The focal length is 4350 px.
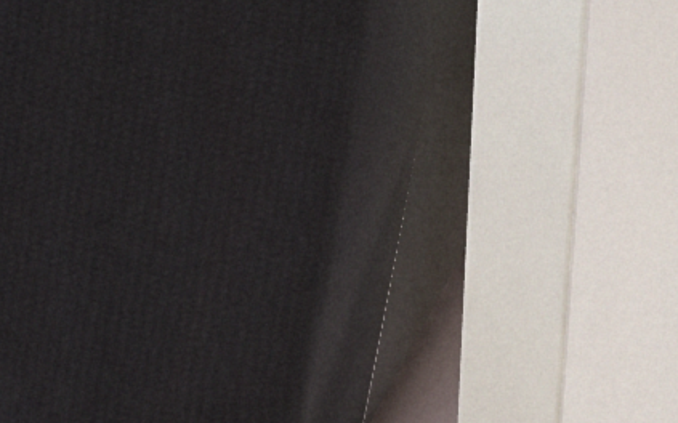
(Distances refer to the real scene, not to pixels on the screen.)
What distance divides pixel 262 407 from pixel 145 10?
0.204 feet

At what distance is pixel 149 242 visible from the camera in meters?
0.570

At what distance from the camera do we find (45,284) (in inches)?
22.43

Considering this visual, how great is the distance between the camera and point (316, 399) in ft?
1.941

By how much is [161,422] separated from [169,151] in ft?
0.129

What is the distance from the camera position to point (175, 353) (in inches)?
22.74

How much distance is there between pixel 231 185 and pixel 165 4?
28mm

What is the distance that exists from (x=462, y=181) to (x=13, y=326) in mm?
78

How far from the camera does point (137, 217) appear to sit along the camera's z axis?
0.568 m

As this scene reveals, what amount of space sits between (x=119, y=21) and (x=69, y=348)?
0.047 meters

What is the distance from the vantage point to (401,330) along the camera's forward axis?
0.612m

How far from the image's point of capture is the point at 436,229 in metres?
0.613

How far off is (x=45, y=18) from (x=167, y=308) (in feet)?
0.149

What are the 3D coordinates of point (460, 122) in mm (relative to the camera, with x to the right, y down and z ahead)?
(17, -12, 609)

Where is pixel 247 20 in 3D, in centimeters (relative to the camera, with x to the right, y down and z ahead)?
(-1.2, -2.5, 56.0)

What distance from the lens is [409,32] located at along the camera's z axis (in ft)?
1.903

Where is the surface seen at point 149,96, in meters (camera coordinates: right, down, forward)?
(-0.024, -0.015, 0.561)

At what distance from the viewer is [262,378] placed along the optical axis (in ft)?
1.916
